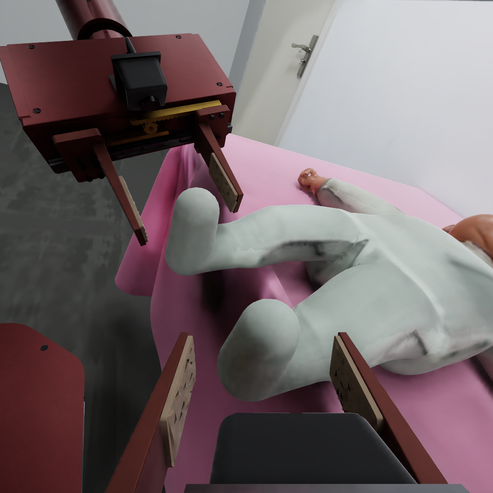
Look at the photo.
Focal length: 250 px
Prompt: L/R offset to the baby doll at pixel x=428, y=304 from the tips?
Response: 11.7 cm to the right

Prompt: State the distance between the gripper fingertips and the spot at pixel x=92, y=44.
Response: about 23.9 cm

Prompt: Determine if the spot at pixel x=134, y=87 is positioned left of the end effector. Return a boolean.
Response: true

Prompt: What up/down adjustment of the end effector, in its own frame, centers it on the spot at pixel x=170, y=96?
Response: 12.8 cm up

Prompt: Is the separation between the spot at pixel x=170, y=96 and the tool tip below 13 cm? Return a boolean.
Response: false

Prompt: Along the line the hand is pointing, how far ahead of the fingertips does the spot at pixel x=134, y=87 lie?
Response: about 6.8 cm

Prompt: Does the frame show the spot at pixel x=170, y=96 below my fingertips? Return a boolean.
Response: false

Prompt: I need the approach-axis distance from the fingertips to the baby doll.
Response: about 5.7 cm

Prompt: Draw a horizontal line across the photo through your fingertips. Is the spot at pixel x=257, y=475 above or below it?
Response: below

